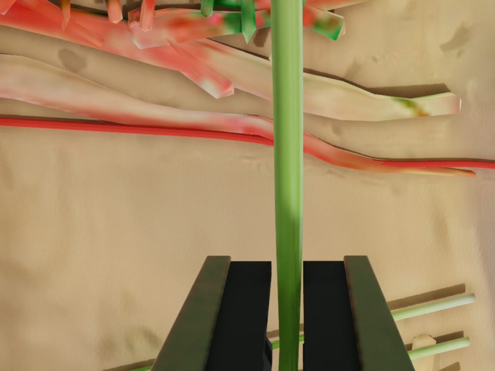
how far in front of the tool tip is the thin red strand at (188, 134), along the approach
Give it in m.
approx. 0.164m

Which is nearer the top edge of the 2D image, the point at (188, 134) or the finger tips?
the point at (188, 134)

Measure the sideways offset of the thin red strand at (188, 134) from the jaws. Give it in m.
0.043m to the left

